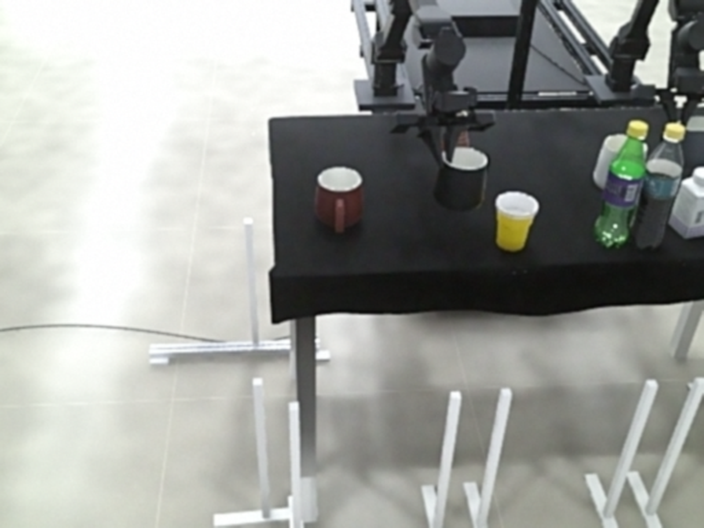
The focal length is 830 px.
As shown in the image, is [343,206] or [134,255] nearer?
[343,206]

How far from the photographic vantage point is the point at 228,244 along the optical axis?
2.797 metres

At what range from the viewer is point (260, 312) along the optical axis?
2523mm

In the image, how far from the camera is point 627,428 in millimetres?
2191

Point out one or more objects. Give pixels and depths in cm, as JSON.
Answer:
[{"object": "green bottle", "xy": [619, 193], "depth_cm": 147.0}, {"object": "yellow paper cup", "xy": [512, 226], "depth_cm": 149.5}, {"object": "red mug", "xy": [345, 204], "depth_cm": 153.8}, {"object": "black mug", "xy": [454, 179], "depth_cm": 149.6}, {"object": "cola bottle", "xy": [656, 200], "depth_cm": 147.3}]

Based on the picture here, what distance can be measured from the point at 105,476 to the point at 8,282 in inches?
34.57

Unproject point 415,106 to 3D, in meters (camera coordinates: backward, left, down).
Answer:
(-2.056, -0.158, -0.388)

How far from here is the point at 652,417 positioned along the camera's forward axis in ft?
7.296

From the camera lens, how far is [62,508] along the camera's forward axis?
1954 mm

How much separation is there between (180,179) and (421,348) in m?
1.228

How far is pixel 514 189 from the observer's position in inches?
67.17

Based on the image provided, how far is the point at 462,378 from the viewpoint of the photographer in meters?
2.321

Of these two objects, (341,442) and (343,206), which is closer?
(343,206)

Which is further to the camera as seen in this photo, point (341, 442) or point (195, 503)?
point (341, 442)

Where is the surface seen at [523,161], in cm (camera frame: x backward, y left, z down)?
(-179.5, -36.9, -22.1)

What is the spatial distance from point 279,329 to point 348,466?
544 millimetres

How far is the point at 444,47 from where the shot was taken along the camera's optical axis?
1.421 m

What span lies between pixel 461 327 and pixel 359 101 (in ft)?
2.632
